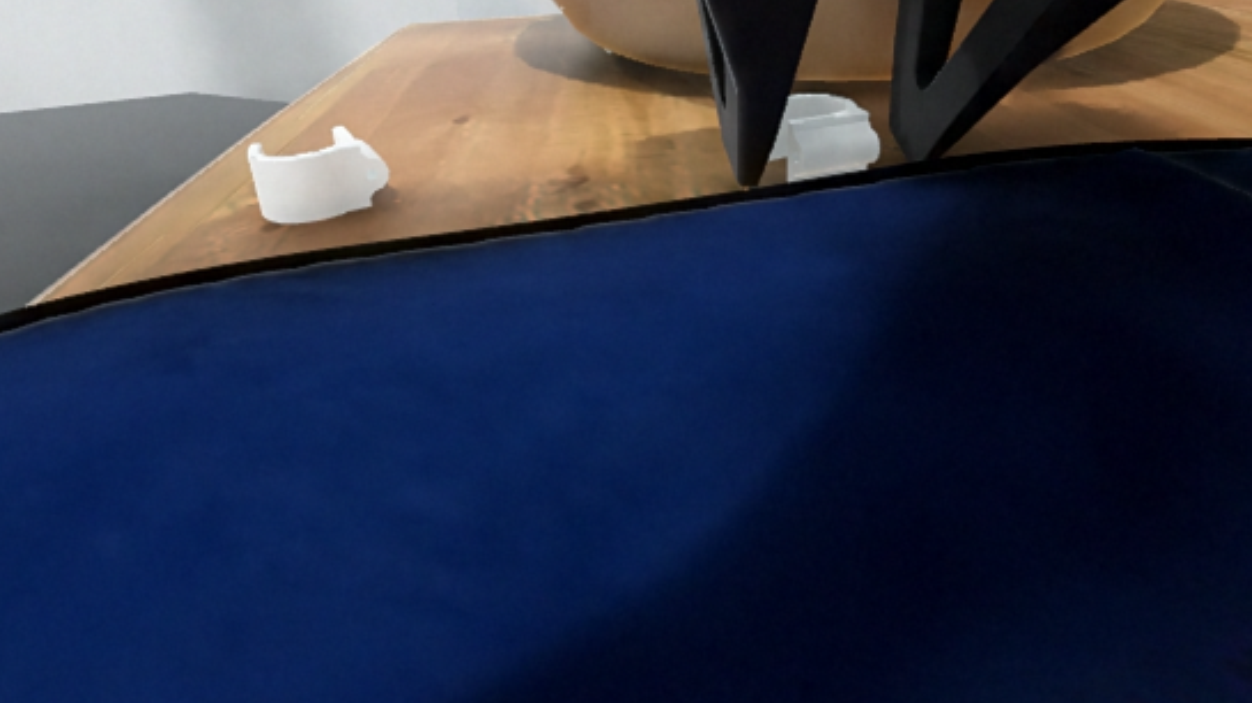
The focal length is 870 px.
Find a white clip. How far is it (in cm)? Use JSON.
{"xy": [299, 196], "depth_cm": 15.5}
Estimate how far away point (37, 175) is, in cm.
39.0
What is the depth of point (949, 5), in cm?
15.6
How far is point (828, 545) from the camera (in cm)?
6.7
